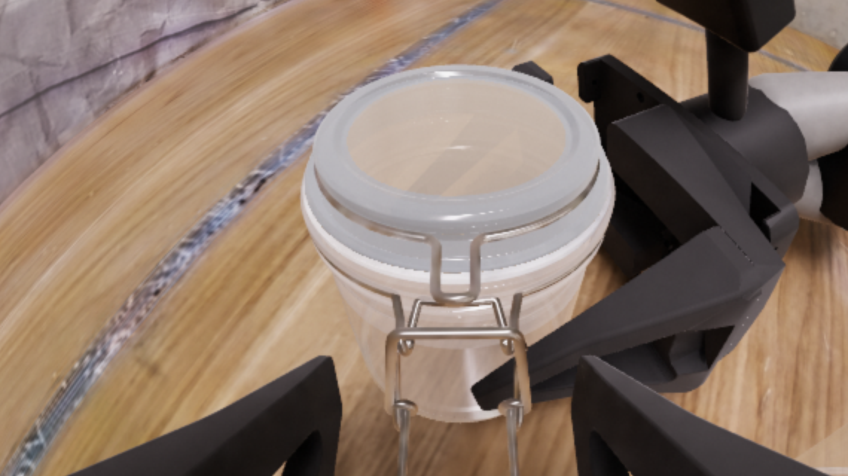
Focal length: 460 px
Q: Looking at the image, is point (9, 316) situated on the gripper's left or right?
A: Left.
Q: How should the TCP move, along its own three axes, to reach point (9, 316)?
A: 268 mm to the left / 38 mm down / 83 mm forward.
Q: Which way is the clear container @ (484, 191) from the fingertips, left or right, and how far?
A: 6 mm to the right.
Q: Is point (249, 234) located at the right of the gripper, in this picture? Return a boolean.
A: False
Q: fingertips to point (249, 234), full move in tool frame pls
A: 104 mm to the left / 16 mm down / 129 mm forward.
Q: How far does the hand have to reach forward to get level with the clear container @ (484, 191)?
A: ~19 mm.
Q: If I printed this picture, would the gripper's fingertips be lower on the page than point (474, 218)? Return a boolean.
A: True.
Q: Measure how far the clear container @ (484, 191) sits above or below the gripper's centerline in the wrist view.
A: 33 mm up.
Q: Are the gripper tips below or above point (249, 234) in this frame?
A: Below.
